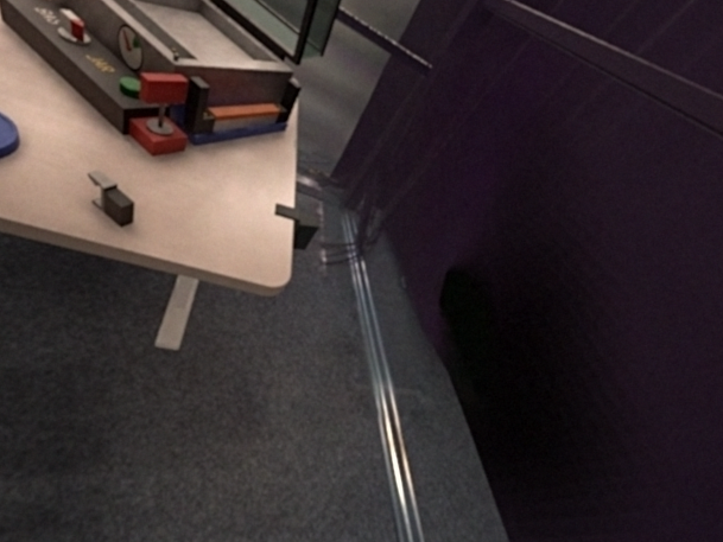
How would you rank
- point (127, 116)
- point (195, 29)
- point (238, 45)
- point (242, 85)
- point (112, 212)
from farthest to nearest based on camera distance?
point (238, 45), point (195, 29), point (242, 85), point (127, 116), point (112, 212)

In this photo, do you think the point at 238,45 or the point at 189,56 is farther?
the point at 238,45

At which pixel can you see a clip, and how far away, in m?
[115,210], 0.231 m

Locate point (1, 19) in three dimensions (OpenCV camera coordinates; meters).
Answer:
(-0.424, -0.287, 0.302)

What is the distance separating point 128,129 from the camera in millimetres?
301

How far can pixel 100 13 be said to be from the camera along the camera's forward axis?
30.8cm

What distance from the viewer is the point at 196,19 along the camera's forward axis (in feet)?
1.489

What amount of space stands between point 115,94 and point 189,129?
2.92 inches

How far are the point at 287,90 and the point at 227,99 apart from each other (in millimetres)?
103

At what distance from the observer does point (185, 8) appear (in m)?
0.450

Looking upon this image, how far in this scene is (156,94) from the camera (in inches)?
10.82

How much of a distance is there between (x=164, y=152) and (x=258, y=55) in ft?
0.841

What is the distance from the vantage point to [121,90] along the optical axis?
293 millimetres

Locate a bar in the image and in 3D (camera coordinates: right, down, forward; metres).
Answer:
(215, 115), at (-0.189, -0.184, 0.355)

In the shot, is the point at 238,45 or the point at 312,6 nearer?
the point at 312,6

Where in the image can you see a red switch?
(169,85)

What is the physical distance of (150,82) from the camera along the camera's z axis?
0.861 feet

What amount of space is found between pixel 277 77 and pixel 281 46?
0.054 m

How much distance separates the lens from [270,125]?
1.500 ft

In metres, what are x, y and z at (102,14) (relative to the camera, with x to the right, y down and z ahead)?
(-0.297, -0.281, 0.308)
